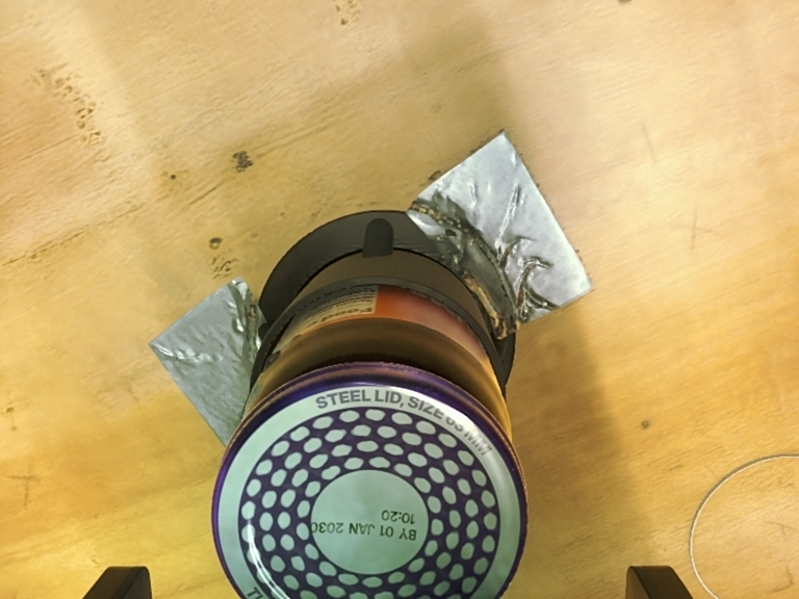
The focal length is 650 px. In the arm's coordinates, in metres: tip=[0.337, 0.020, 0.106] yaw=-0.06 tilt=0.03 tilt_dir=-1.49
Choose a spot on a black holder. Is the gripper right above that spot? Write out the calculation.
Black holder: at (359, 260)
Going straight down, the gripper lands at: (389, 541)
Gap right in the image: about -0.012 m
Gap up in the image: about 0.042 m
Image right, in the arm's axes = (cos(yaw), sin(yaw)) = (cos(-0.06), sin(-0.06)) = (0.998, -0.060)
Image up, in the arm's axes = (-sin(yaw), cos(yaw)) = (0.060, 0.998)
Move = gap right * image right + gap up * image up = -0.012 * (0.998, -0.060) + 0.042 * (0.060, 0.998) = (-0.009, 0.043) m
New position = tip + move = (0.337, 0.020) + (-0.009, 0.043) = (0.328, 0.063) m
Length of the move = sqrt((-0.009)^2 + 0.043^2) = 0.044 m
Lined up (within 0.02 m)? 0.044 >= 0.02, so no
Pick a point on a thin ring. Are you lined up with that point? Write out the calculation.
Thin ring: at (764, 459)
Going straight down, the gripper lands at: (389, 541)
Gap right in the image: about 0.157 m
Gap up in the image: about -0.049 m, after correcting for the viewing angle (in raw pixels, the point is above the landing spot)
Image right, in the arm's axes = (cos(yaw), sin(yaw)) = (cos(-0.06), sin(-0.06)) = (0.998, -0.060)
Image up, in the arm's axes = (-sin(yaw), cos(yaw)) = (0.060, 0.998)
Move = gap right * image right + gap up * image up = 0.157 * (0.998, -0.060) + (-0.049) * (0.060, 0.998) = (0.154, -0.058) m
New position = tip + move = (0.337, 0.020) + (0.154, -0.058) = (0.491, -0.038) m
Length of the move = sqrt(0.154^2 + (-0.058)^2) = 0.165 m
Lined up (within 0.02 m)? 0.165 >= 0.02, so no
